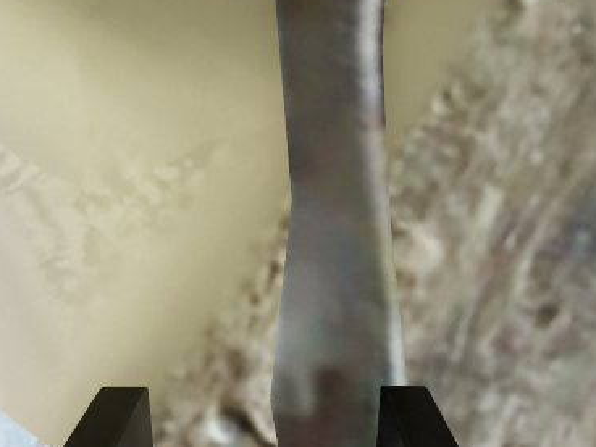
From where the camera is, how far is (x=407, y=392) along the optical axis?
68 millimetres

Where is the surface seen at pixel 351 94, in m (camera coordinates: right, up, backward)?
(0.010, 0.024, -0.070)

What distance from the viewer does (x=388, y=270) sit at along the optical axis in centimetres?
7.4

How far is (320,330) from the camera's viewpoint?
0.074 meters

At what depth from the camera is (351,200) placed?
7.2 cm

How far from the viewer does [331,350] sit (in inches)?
2.94

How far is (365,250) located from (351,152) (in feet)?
0.061

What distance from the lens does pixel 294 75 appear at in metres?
0.070

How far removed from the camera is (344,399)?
2.98 inches

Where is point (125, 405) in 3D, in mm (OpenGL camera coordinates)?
(-28, -29, -64)

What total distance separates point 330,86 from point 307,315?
43 mm

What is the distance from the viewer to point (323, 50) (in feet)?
0.228

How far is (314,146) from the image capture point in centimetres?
7.1

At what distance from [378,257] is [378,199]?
0.43 inches

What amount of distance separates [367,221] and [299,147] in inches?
0.74

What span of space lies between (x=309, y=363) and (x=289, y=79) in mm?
53

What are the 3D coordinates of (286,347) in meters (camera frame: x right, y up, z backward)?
(-0.002, -0.023, -0.075)
